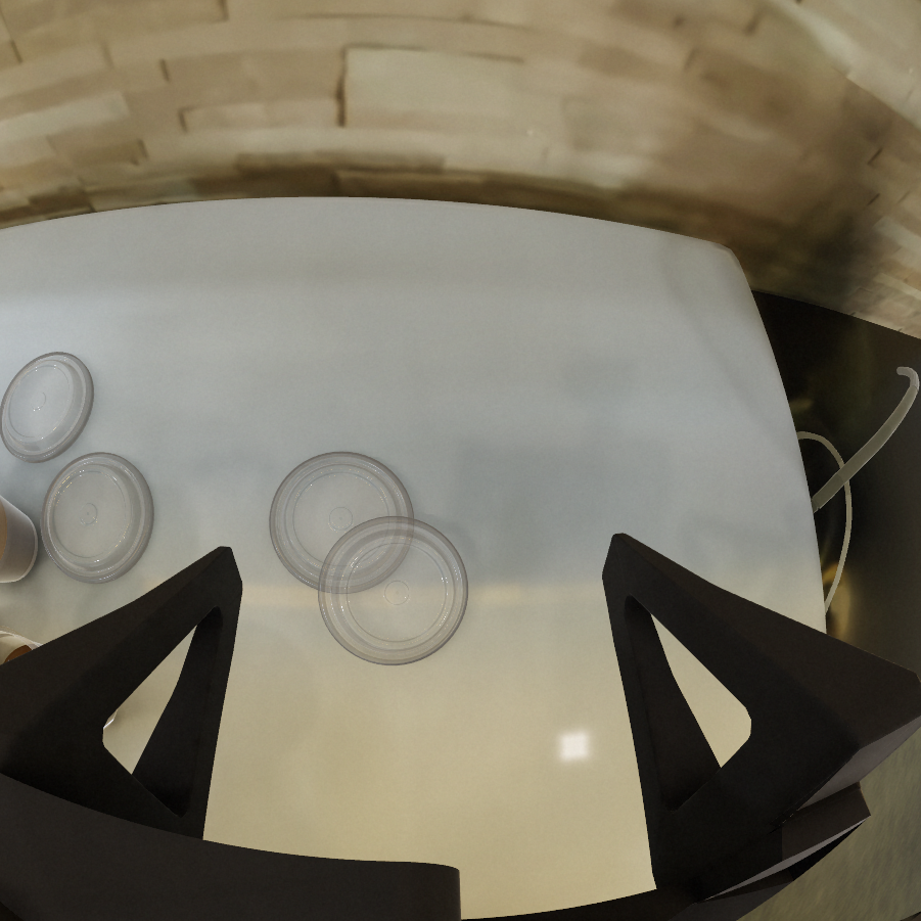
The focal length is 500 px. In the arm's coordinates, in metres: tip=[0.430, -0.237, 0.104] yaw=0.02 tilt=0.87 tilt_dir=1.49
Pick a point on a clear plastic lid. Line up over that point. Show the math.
Clear plastic lid: pixel (354, 595)
Going straight down, the gripper lands at: (382, 597)
Offset right in the image ≈ -0.017 m
Offset up in the image ≈ 0.000 m
Image right, in the arm's axes = (cos(yaw), sin(yaw)) = (cos(0.02), sin(0.02)) = (1.000, 0.020)
Image up, in the arm's axes = (-sin(yaw), cos(yaw)) = (-0.020, 1.000)
Move = offset right × image right + offset up × image up = -0.017 × (1.000, 0.020) + 0.000 × (-0.020, 1.000) = (-0.017, 0.000) m
Target = tip + move = (0.430, -0.237) + (-0.017, 0.000) = (0.413, -0.237) m
Length of the move = √((-0.017)² + 0.000²) = 0.017 m
Lined up before the move (within 0.02 m)? 0.017 < 0.02, so yes
